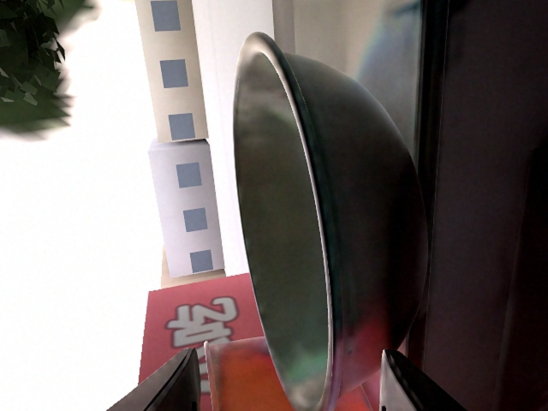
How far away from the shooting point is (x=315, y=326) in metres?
0.25

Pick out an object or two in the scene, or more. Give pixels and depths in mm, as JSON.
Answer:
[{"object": "bowl", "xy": [323, 199], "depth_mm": 111}]

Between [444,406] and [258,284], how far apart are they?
21.8 cm

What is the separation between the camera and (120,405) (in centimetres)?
6.6

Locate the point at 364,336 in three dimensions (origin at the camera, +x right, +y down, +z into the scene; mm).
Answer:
(31, 45, 130)

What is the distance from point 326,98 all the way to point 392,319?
3.28 inches

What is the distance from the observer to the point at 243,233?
29.1cm

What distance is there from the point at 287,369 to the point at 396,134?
15.1cm

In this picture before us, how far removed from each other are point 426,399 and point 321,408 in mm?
86

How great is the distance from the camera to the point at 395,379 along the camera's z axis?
0.07 metres

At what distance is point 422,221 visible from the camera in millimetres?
144

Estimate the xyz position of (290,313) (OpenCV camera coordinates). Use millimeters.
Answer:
(12, 75, 261)

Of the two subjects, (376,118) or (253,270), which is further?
(253,270)

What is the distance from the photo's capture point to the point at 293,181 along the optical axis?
28.1 centimetres

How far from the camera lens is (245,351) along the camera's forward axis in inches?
10.91

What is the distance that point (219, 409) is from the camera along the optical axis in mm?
229

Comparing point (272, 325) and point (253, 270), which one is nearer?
point (272, 325)

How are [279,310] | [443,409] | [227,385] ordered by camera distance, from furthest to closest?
[279,310], [227,385], [443,409]
